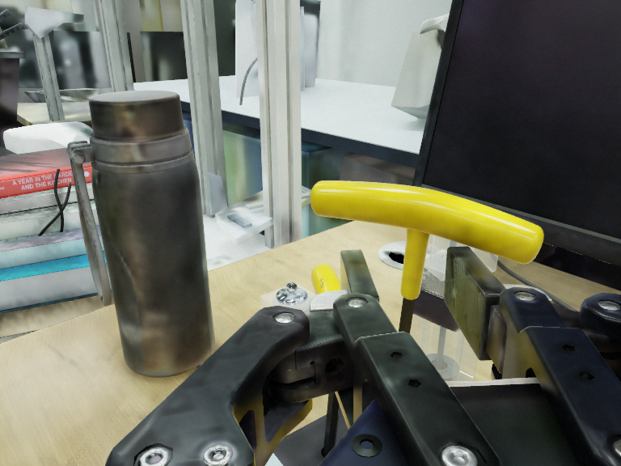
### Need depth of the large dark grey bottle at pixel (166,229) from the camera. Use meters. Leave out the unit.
0.381

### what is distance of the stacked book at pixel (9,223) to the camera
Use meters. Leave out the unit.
0.605

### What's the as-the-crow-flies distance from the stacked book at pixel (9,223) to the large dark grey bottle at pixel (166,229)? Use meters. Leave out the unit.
0.341

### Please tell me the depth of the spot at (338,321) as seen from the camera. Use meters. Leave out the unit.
0.121

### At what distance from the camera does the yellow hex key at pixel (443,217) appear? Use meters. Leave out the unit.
0.168

